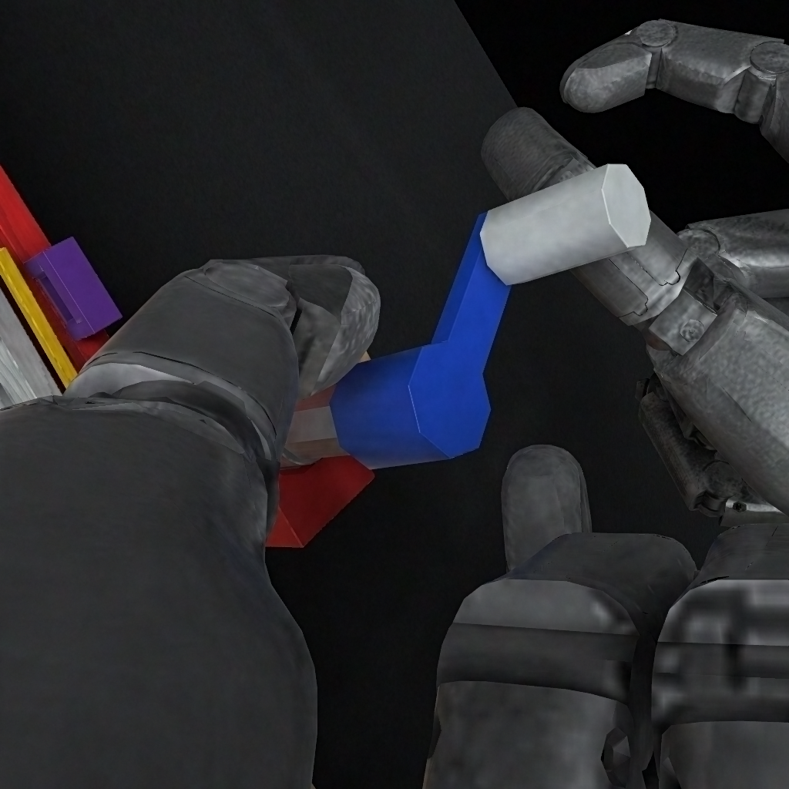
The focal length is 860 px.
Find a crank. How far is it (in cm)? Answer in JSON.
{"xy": [419, 414], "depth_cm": 13.6}
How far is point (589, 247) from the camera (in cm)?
14.2
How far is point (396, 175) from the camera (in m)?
0.397
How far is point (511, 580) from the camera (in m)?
0.068
